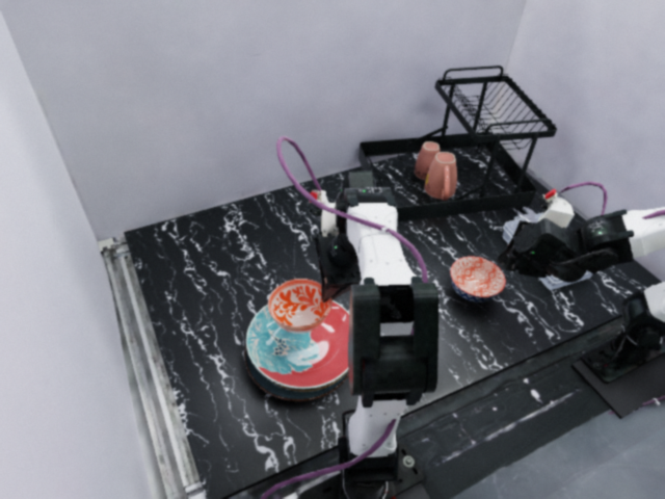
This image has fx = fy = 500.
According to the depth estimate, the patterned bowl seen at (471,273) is 114.4cm from the camera.
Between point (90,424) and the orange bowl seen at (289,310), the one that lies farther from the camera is the orange bowl seen at (289,310).
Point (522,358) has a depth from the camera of 101.6cm.
